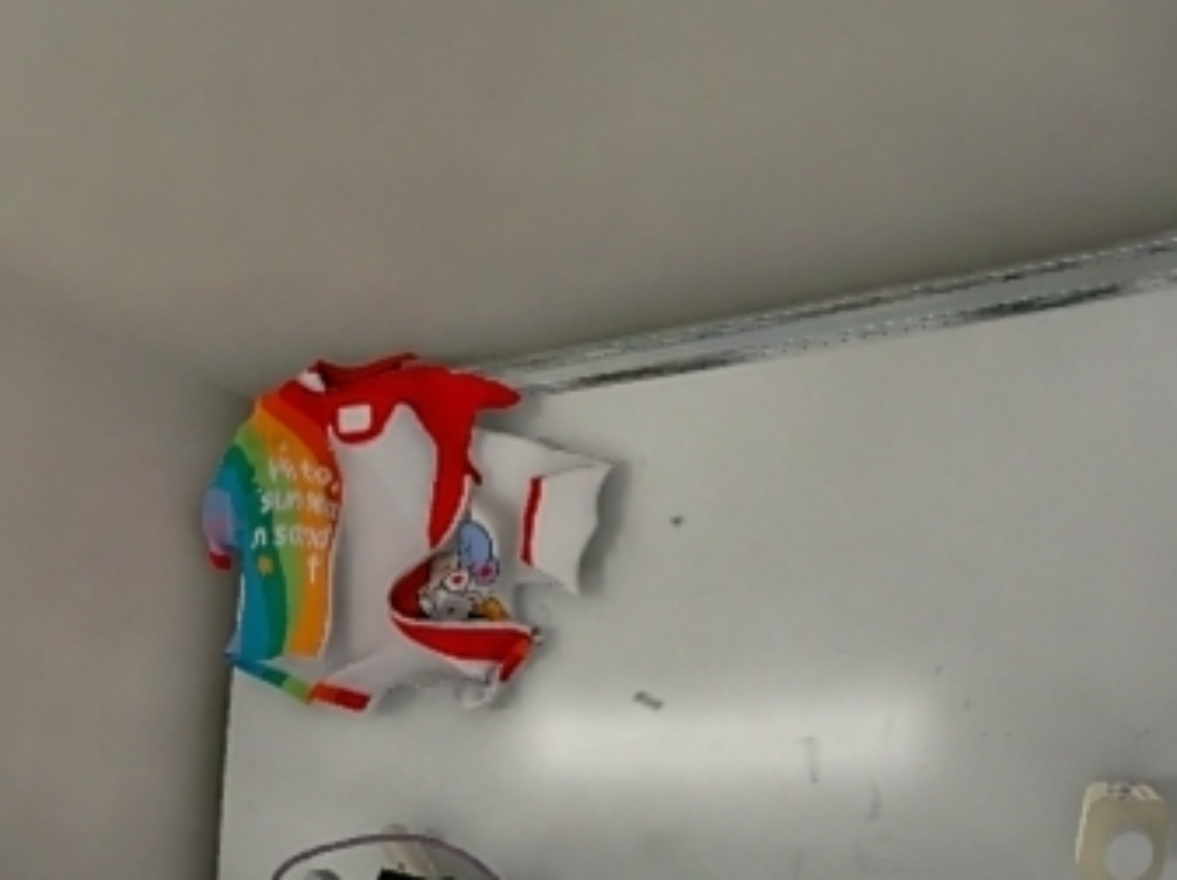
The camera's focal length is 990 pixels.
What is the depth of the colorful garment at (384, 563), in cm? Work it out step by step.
Physical size ≈ 38.5 cm
Edges: (338, 705), (449, 370)
Size in pixels = sqrt((449 - 338)^2 + (705 - 370)^2) = 353 px
Depth = focal length * physical size / size in pixels = 990 * 38.5 / 353 = 108.0 cm
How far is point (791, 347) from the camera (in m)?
0.93
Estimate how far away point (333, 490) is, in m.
1.12
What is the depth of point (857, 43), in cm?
59.6
